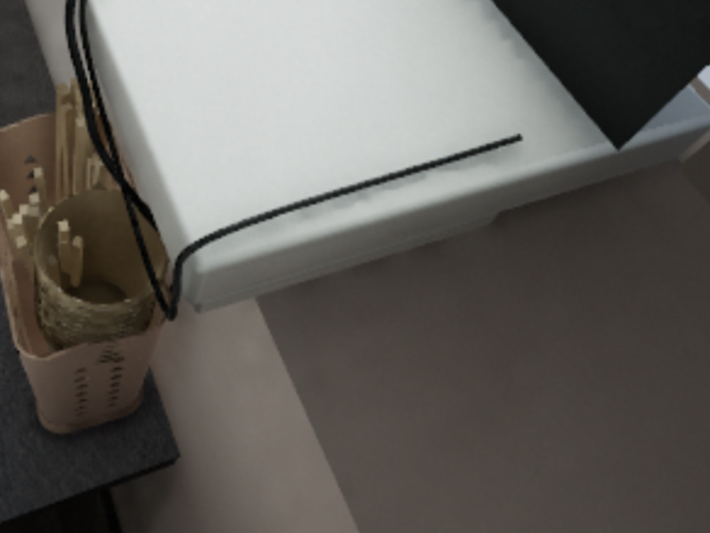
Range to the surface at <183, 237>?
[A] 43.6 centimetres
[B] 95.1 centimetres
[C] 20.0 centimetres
C
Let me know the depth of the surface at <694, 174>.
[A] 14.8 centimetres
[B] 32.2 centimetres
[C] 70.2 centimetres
B
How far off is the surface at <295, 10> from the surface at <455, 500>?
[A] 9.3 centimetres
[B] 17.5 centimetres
B
